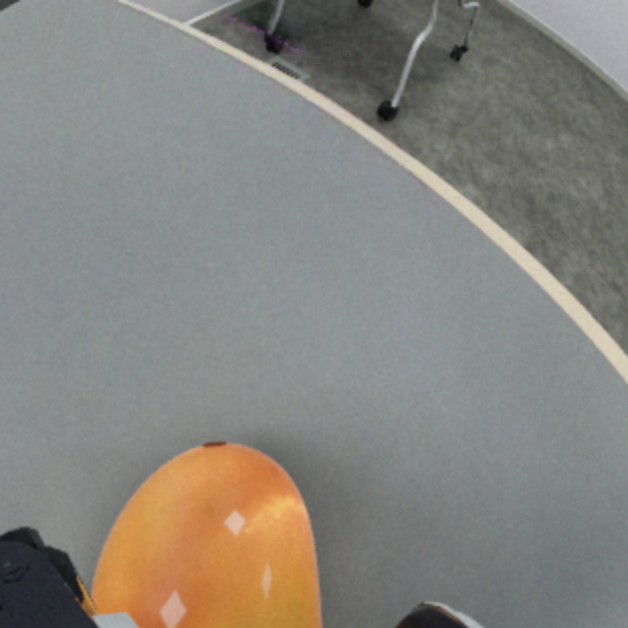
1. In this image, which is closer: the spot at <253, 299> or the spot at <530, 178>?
The spot at <253, 299>.
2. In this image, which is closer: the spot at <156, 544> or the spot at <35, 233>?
The spot at <156, 544>.
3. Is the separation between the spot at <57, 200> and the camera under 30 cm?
Yes.
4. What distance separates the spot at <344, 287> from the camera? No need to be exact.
20 cm.
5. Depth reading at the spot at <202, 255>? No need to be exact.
19 cm.
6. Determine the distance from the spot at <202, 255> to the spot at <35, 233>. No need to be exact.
8 cm.
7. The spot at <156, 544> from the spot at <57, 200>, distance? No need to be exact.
16 cm.
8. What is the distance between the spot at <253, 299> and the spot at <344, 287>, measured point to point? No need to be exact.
4 cm.
